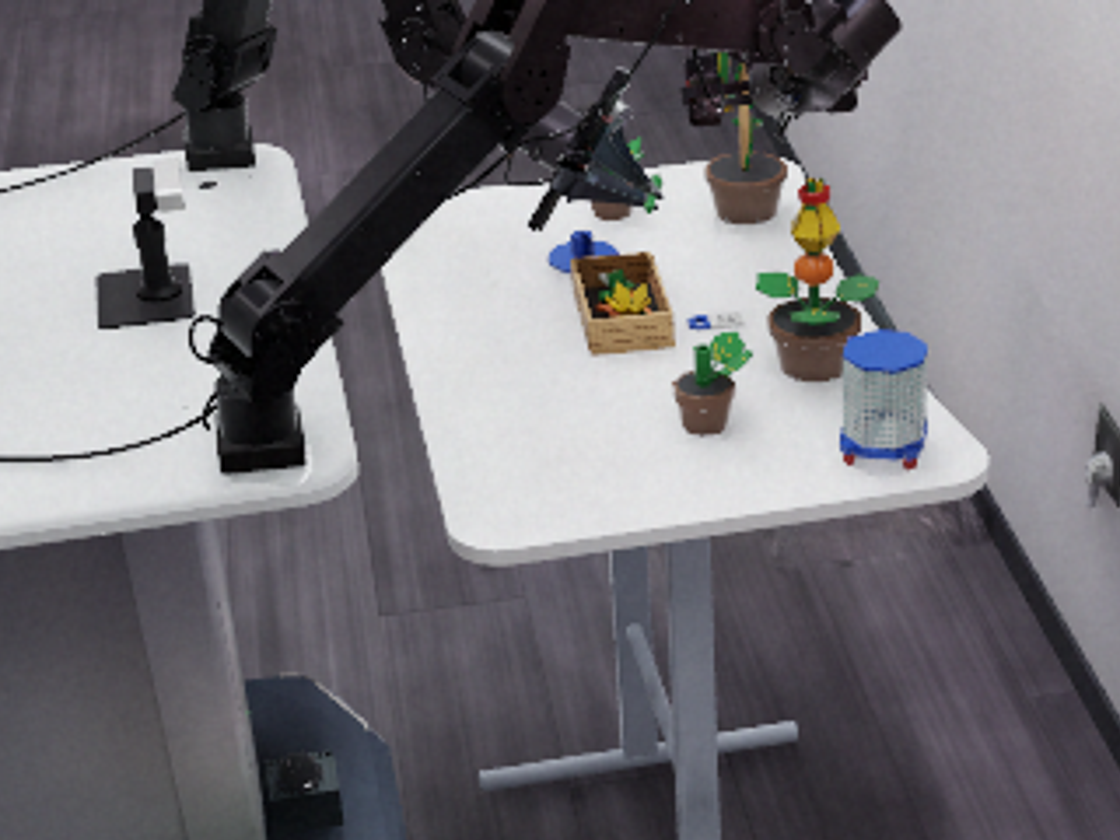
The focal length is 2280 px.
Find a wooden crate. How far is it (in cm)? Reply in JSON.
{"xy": [642, 264], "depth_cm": 222.2}
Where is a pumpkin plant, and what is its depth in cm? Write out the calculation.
Pixel: (817, 320)
Edges: (766, 273), (860, 312)
Apparent size = sqrt((860 - 766)^2 + (312 - 273)^2) = 102 px
Physical size: about 9.4 cm
Distance from the camera = focal length * physical size / apparent size = 2280 * 9.4 / 102 = 210.1 cm
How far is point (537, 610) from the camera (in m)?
2.960
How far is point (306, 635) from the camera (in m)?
2.928
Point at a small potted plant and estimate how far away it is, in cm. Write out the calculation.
Pixel: (701, 383)
Edges: (691, 433), (723, 332)
Apparent size = sqrt((723 - 691)^2 + (433 - 332)^2) = 106 px
Physical size: about 9.4 cm
Distance from the camera = focal length * physical size / apparent size = 2280 * 9.4 / 106 = 202.2 cm
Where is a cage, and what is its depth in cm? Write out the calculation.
Pixel: (894, 383)
Edges: (882, 458), (888, 329)
Apparent size = sqrt((888 - 882)^2 + (458 - 329)^2) = 129 px
Physical size: about 10.9 cm
Distance from the camera = focal length * physical size / apparent size = 2280 * 10.9 / 129 = 192.7 cm
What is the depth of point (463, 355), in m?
2.128
